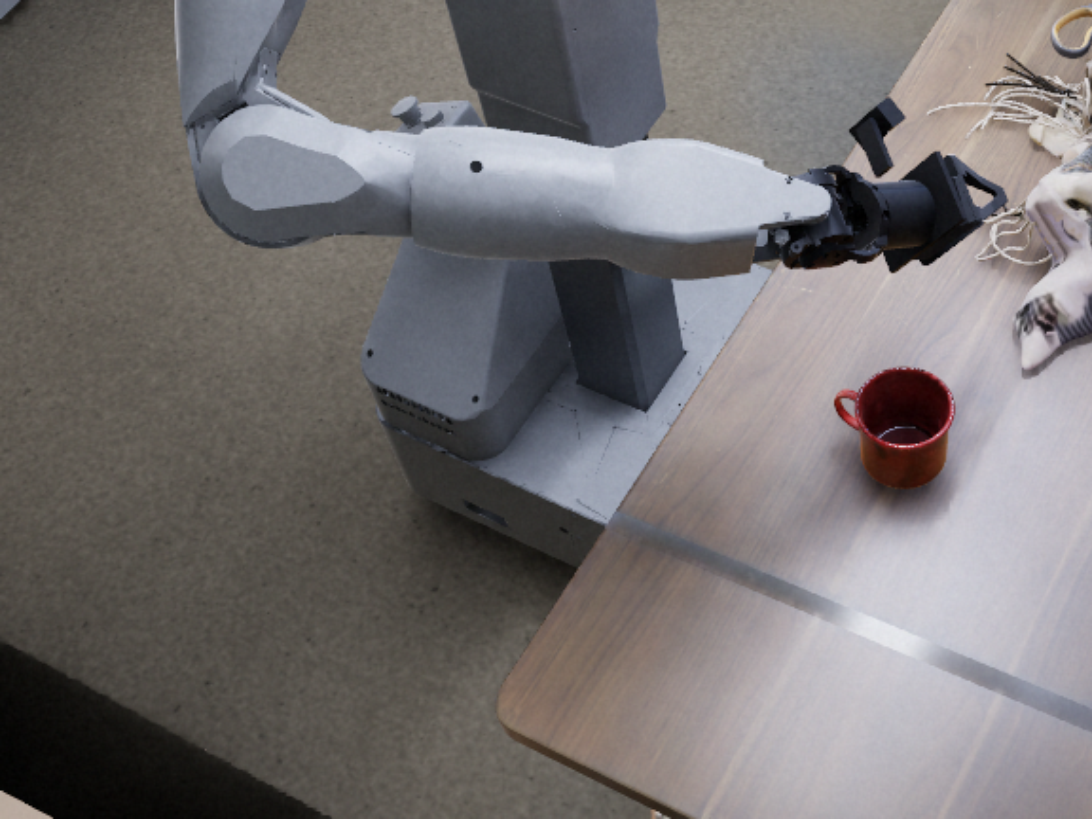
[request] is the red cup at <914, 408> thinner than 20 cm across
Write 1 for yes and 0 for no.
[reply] 1
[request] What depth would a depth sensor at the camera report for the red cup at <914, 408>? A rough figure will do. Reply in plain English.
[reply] Close to 154 cm.
